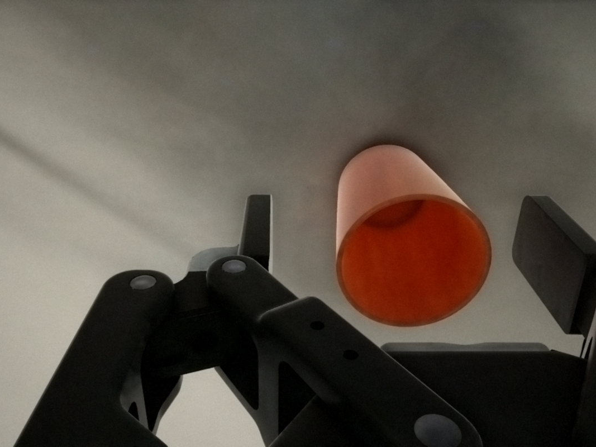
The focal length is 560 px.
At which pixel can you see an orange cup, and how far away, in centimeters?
(425, 260), 17.8 centimeters

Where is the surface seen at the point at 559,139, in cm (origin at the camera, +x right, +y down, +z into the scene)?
(8.8, -2.8, 19.0)

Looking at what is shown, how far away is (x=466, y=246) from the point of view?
0.16m

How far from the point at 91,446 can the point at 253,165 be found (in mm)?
127

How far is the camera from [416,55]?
17.6 centimetres

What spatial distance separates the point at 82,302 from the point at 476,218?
15.2 centimetres

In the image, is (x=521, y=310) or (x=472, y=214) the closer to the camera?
(x=472, y=214)

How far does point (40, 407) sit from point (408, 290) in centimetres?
11.4

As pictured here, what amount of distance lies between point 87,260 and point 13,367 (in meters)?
0.07

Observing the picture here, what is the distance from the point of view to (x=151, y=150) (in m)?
0.19

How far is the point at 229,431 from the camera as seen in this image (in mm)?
249

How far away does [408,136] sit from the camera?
0.618ft

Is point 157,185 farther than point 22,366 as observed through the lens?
No

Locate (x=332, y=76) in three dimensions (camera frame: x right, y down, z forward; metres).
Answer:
(0.011, -0.047, 0.179)

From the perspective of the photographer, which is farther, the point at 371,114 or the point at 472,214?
the point at 371,114

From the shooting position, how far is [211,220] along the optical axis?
201mm

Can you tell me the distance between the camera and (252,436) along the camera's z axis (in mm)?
251

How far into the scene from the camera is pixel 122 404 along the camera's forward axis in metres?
0.08
